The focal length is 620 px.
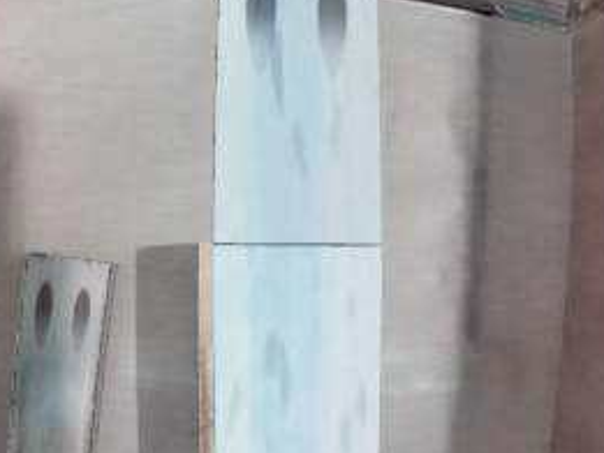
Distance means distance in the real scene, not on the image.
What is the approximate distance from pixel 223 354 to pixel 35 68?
0.249 m

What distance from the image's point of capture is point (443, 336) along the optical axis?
350 mm

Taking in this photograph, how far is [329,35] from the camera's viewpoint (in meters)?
0.158

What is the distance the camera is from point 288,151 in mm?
155

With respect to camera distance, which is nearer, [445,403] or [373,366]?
[373,366]

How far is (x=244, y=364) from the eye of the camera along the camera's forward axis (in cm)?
15.1

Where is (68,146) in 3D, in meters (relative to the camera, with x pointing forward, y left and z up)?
(0.322, 0.129, 0.045)

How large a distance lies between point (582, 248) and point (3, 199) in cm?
34.1

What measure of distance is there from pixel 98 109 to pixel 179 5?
0.076 m

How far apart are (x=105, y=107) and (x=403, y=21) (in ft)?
0.601

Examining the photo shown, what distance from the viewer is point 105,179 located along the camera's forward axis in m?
0.325

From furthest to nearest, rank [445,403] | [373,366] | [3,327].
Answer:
[445,403] > [3,327] > [373,366]

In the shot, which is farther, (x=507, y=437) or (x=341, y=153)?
(x=507, y=437)

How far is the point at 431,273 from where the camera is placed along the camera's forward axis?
351 millimetres

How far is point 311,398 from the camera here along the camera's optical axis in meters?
0.153

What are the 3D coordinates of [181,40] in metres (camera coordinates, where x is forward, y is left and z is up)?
(0.335, 0.068, 0.106)

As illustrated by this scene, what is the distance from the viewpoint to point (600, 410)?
0.311 metres
